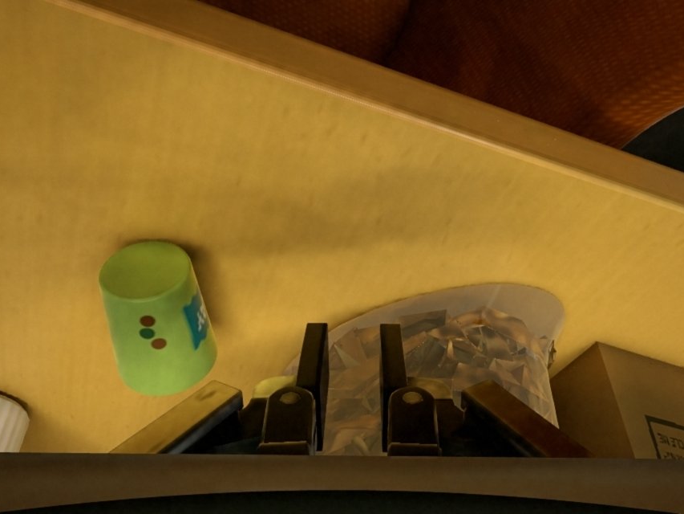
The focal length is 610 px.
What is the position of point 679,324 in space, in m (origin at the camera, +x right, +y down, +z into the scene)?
(0.167, 0.033, 0.298)

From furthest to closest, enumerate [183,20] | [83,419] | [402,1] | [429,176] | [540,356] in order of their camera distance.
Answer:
[402,1], [83,419], [540,356], [429,176], [183,20]

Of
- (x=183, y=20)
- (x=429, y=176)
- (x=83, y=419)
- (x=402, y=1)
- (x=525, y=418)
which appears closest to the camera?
(x=525, y=418)

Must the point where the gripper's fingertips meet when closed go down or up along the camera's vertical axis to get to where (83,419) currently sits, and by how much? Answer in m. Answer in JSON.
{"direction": "down", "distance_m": 0.069}

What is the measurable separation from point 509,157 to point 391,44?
32.6 centimetres

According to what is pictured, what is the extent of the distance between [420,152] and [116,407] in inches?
9.93

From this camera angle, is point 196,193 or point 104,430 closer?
point 196,193

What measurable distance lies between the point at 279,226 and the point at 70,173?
0.271 feet

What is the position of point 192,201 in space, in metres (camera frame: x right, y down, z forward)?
(-0.060, -0.022, 0.250)

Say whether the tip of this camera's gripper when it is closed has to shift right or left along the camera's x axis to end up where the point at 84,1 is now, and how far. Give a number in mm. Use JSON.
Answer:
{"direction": "left", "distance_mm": 84}

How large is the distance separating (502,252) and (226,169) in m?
0.122

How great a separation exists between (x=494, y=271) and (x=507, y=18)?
0.201 metres

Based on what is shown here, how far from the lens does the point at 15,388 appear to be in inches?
14.10

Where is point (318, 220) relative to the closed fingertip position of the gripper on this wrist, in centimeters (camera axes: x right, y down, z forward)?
(-1.4, -4.6, 5.2)

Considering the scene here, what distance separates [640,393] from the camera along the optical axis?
0.297 meters

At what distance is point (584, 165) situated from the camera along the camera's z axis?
237 mm

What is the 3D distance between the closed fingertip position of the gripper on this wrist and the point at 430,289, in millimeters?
91

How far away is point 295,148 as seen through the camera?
0.229 meters

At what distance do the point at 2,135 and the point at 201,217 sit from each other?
76mm

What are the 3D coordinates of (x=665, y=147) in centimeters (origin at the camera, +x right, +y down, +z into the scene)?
(60.0, -20.3, 111.4)

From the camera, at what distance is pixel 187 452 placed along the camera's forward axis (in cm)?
14.3

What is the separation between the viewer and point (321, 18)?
497 mm

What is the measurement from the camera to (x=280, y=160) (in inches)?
9.18

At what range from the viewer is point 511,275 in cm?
27.6

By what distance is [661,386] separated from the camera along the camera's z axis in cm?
30.7

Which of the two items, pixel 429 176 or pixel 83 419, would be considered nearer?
pixel 429 176

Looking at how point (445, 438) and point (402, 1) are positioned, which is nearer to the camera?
point (445, 438)
